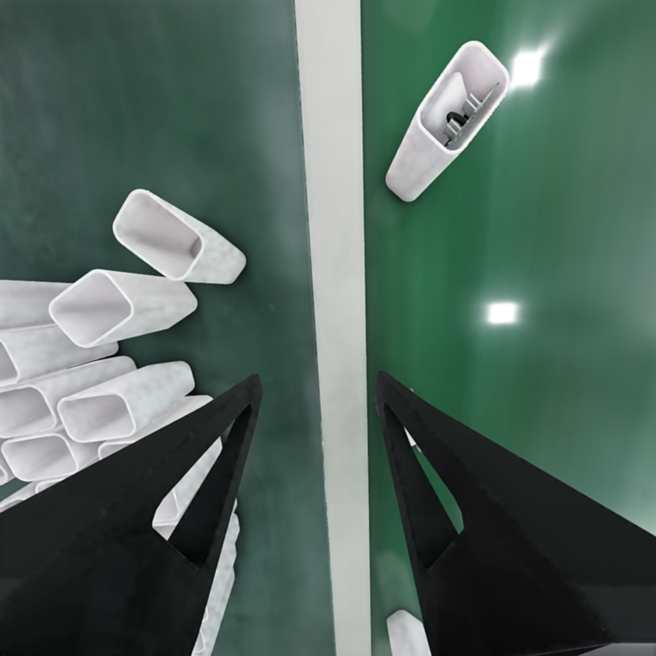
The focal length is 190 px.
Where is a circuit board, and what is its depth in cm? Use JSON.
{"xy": [441, 113], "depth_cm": 9.9}
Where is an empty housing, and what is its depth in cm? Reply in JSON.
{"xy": [127, 403], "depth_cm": 11.3}
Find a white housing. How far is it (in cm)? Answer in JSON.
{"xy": [132, 307], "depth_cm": 10.4}
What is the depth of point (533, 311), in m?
0.17
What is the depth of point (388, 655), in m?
0.24
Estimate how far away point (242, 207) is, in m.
0.14
